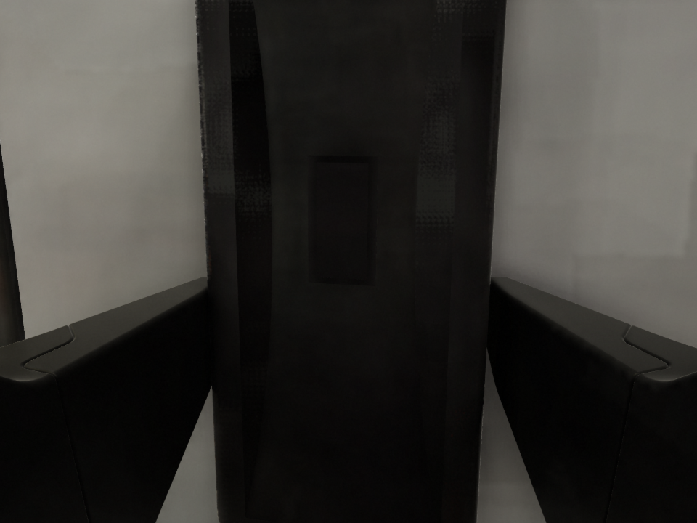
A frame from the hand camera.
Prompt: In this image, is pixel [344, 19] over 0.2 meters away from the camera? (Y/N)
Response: N

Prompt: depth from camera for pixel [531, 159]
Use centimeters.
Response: 10.9 centimeters

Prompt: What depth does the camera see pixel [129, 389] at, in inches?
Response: 2.9 inches

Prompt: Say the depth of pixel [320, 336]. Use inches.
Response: 3.7 inches

